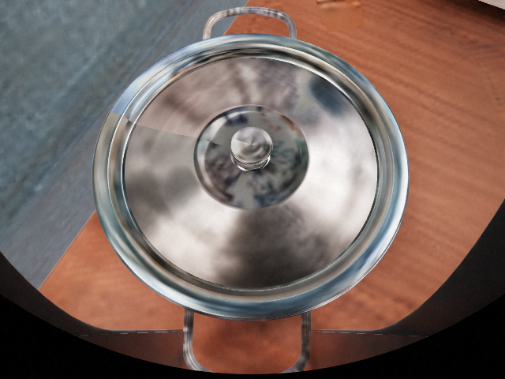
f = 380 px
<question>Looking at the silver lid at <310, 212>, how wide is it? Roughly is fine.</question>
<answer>Approximately 10 cm.</answer>
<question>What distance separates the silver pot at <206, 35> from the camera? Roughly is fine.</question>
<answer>Approximately 15 cm.</answer>
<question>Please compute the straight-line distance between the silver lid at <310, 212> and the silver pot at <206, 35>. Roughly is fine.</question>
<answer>Approximately 8 cm.</answer>
